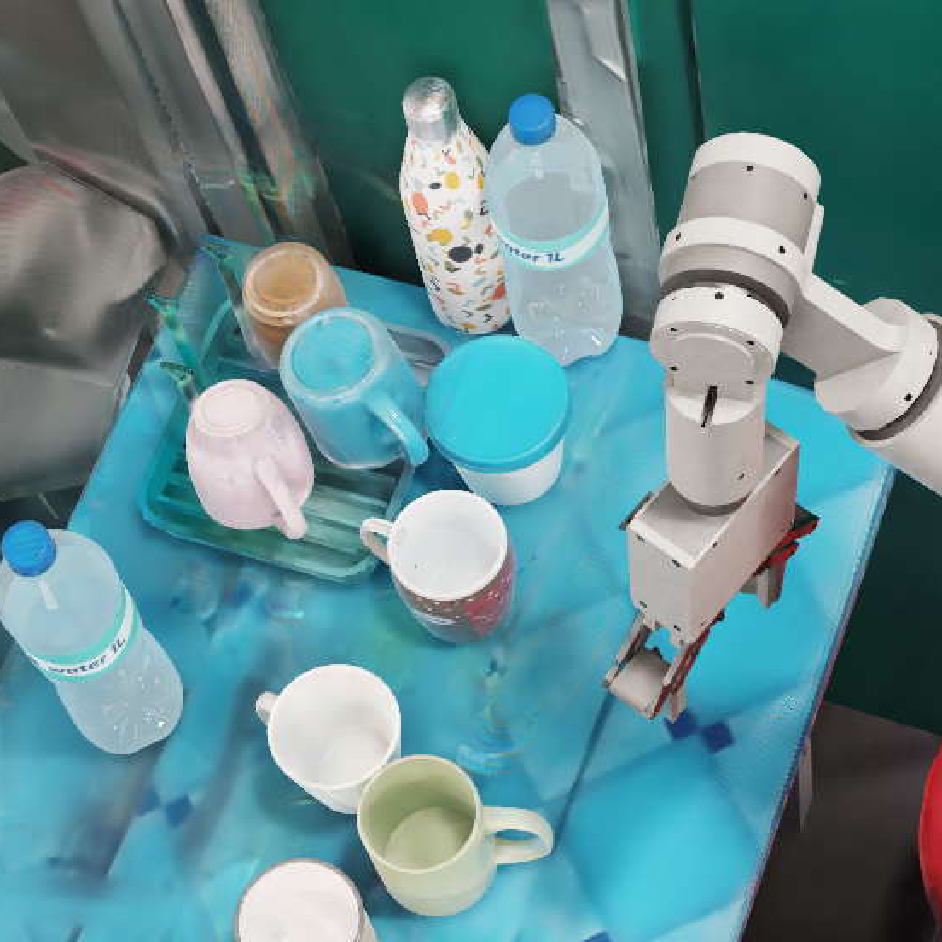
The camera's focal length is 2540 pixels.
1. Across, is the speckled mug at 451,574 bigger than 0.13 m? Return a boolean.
False
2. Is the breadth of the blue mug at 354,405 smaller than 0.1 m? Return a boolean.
True
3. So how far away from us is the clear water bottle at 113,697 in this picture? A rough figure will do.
Approx. 1.7 m
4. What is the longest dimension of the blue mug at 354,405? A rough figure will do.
Approx. 0.1 m
